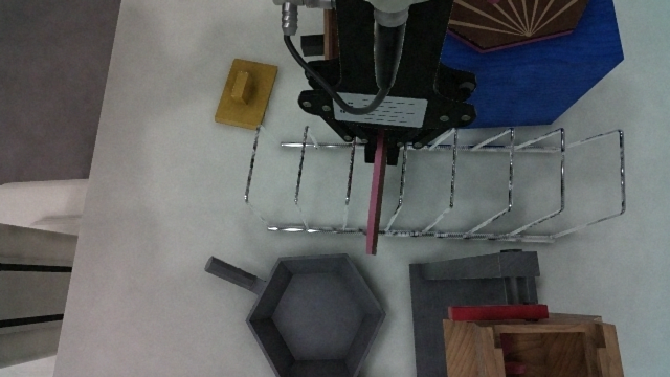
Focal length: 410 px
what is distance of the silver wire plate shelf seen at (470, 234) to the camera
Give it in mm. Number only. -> 360
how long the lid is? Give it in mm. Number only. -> 71
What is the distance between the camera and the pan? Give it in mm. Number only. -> 360
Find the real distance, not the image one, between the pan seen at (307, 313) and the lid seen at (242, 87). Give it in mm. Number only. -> 218
